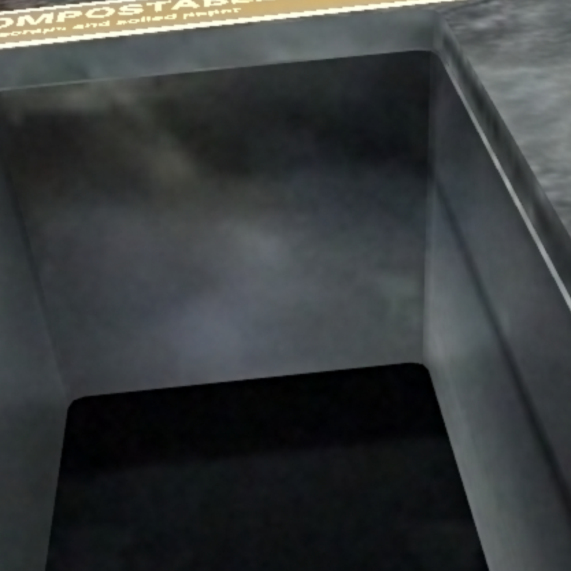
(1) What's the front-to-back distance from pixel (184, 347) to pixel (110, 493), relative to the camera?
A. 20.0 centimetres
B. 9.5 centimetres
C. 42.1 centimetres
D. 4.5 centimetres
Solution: A
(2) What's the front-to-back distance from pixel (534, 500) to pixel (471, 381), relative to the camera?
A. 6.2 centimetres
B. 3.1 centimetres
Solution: A
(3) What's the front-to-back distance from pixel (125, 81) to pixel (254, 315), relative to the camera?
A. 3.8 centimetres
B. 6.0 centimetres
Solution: B
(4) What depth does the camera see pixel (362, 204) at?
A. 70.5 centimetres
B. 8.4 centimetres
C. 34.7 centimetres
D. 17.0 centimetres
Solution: C
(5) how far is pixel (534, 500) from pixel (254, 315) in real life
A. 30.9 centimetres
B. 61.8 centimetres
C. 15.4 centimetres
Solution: C
